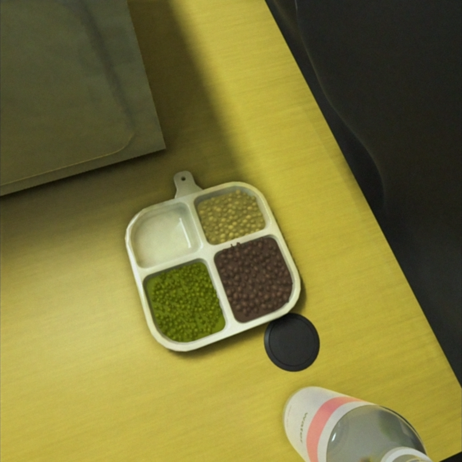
To grasp the reddish-brown beans seen at 250,267, the gripper must open about 2.8 inches.
The photo places the reddish-brown beans seen at 250,267 at a depth of 14.8 inches.
The real-world width of the mung beans seen at 189,307 is close to 2.7 inches.
Edge to edge, the white divided dish spans 6.6 inches.
